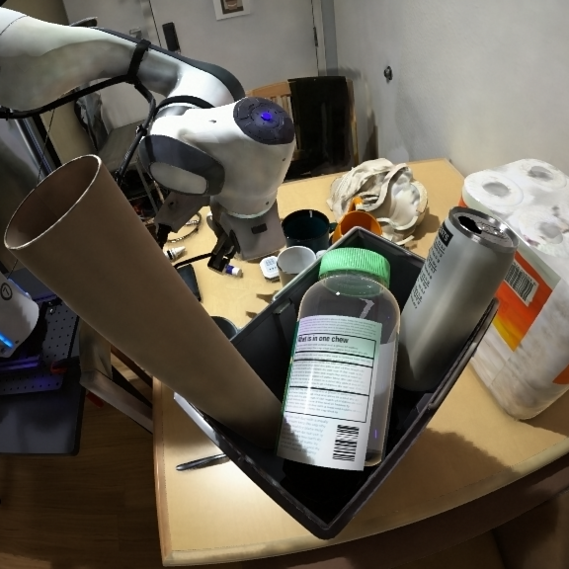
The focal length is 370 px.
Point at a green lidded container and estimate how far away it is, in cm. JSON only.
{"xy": [334, 322], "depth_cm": 24.5}
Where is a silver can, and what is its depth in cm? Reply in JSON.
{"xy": [462, 286], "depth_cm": 22.4}
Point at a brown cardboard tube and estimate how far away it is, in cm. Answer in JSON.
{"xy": [102, 245], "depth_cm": 10.5}
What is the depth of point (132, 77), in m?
0.375
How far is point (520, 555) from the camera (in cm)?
53.8
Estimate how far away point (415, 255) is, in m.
0.308
